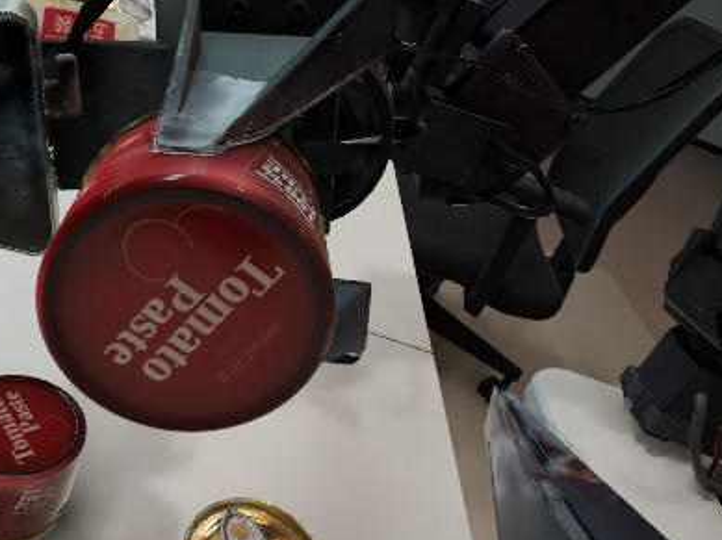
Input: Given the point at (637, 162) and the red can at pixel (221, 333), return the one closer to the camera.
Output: The red can at pixel (221, 333).
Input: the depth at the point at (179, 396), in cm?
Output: 13.0 centimeters.
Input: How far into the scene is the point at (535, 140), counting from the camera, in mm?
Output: 320 millimeters.
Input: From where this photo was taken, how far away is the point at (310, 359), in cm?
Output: 12.8 centimeters.
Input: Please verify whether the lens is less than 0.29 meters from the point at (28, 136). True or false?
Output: True.
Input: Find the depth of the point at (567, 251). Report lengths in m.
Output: 1.716 meters.
